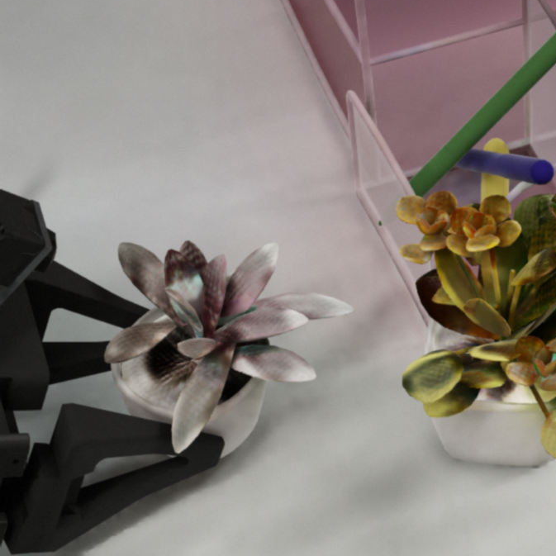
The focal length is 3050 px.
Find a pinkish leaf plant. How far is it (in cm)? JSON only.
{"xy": [190, 356], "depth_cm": 116.8}
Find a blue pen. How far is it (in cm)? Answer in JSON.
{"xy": [491, 164], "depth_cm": 126.5}
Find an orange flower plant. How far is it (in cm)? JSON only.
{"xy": [514, 351], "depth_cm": 114.2}
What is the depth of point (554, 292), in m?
1.181
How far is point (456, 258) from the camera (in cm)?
117.9
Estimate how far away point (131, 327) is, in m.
1.186
